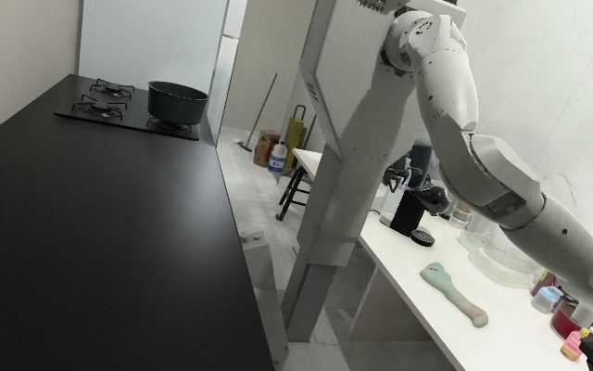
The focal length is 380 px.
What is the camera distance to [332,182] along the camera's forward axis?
4.015 ft

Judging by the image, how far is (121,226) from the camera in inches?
30.49

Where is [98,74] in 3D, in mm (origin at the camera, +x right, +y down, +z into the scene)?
(-932, -521, 1807)

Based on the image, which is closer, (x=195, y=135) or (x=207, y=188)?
(x=207, y=188)

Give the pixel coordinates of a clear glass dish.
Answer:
(476,259)

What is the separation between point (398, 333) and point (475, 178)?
5.333ft

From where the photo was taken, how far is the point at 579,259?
657mm

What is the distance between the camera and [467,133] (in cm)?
67.0

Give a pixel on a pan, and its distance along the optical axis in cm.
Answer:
[193,103], 132.9 cm

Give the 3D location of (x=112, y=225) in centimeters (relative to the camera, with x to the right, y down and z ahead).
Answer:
(-36.8, 8.1, 76.8)

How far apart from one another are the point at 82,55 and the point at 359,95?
1.38 metres

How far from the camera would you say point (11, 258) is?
0.61 meters

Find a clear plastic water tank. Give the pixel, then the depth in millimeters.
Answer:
(388, 215), 1728 millimeters

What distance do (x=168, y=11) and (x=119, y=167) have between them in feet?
3.54

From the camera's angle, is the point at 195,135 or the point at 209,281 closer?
the point at 209,281

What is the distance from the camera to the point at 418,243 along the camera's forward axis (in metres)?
1.66

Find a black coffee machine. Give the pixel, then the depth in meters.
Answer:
(412, 211), 1.662 meters

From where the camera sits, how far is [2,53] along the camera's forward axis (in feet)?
3.27

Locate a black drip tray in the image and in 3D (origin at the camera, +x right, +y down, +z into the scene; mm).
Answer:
[422,240], at (539, 237, 1648)

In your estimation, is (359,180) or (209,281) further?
(359,180)

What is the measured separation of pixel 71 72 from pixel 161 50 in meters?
0.42

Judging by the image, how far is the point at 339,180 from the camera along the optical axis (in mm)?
1199
